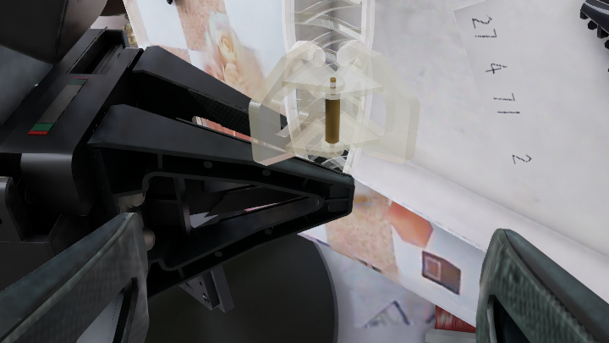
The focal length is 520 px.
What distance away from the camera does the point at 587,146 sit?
204 mm

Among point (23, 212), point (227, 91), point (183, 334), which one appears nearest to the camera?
point (23, 212)

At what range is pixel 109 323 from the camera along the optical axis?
0.09m

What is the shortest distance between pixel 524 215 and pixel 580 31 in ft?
0.29

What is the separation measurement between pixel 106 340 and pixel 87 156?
0.223 feet

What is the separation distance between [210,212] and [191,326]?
697 mm

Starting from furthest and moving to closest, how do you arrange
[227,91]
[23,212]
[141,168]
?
1. [227,91]
2. [141,168]
3. [23,212]

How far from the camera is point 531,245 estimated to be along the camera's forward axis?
92 millimetres

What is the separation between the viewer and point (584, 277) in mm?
213

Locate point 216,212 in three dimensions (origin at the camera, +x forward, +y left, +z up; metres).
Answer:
(0.205, 0.034, -0.016)

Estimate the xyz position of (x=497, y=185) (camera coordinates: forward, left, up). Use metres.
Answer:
(0.243, -0.090, -0.007)

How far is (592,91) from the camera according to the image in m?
0.19

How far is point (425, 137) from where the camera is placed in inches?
10.27

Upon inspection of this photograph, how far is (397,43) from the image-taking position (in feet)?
0.81

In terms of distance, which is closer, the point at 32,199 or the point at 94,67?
the point at 32,199

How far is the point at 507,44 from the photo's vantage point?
20.8 cm

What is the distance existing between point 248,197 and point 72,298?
0.13 meters

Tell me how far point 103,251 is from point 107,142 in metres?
0.07

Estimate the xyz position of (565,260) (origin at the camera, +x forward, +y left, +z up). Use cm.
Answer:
(22.1, -11.0, -3.7)

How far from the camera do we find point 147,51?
18.5cm

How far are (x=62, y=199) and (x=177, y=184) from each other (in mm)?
36

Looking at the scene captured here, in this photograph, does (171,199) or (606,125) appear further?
(606,125)

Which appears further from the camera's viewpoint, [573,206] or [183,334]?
[183,334]
